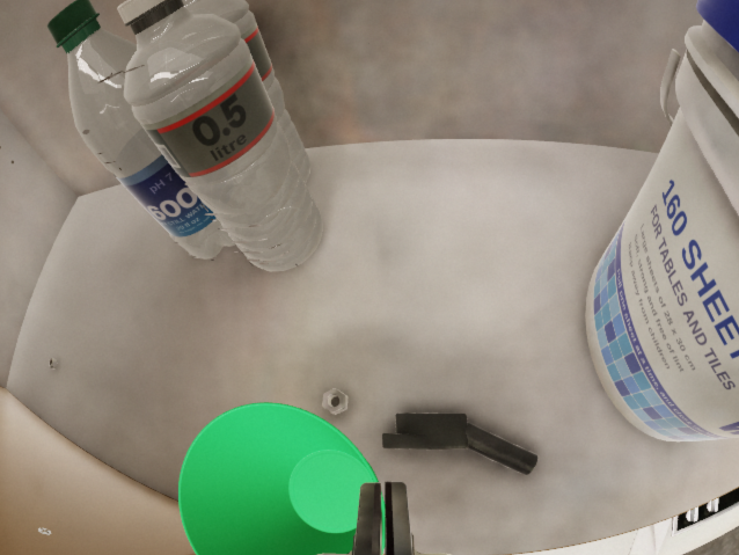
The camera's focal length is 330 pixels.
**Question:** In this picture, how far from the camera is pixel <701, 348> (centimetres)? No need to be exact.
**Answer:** 8

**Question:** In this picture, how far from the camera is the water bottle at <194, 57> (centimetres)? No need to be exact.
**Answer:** 10

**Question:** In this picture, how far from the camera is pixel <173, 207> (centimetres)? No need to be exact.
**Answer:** 20

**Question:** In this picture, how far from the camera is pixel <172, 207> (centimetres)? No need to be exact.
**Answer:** 20

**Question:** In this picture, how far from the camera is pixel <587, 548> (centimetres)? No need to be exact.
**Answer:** 42

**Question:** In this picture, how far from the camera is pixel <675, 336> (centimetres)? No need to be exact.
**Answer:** 9

